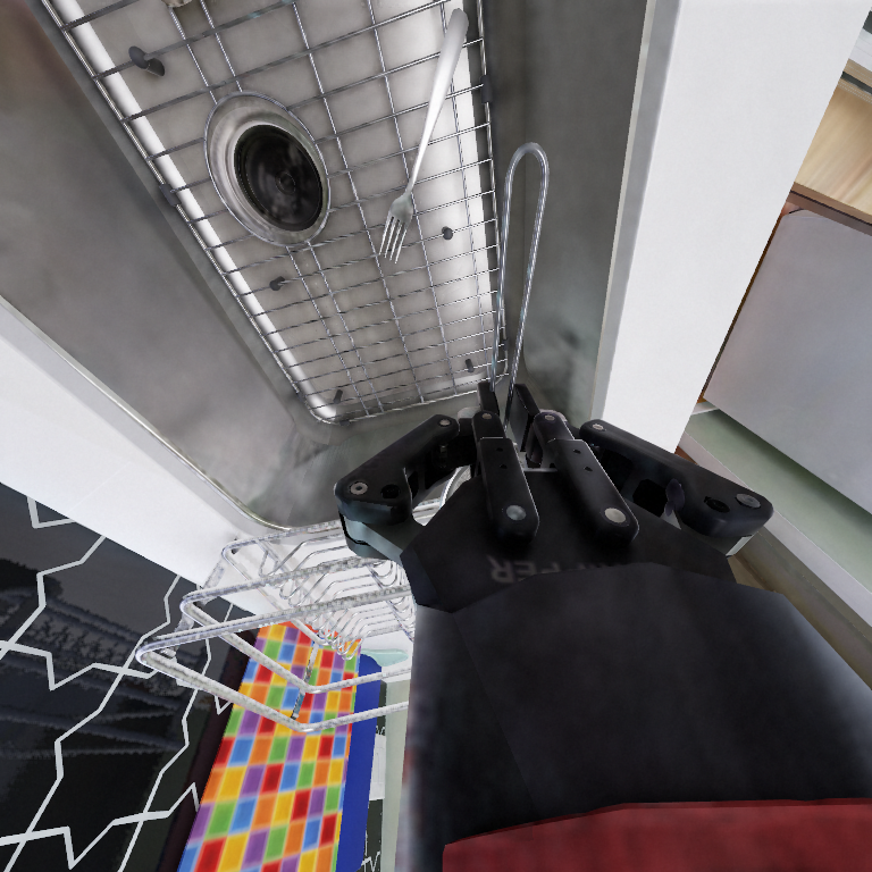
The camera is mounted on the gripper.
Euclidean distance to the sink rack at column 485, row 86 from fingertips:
13.1 inches
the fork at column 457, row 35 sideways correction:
Left by 0.9 inches
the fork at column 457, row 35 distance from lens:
10.1 inches
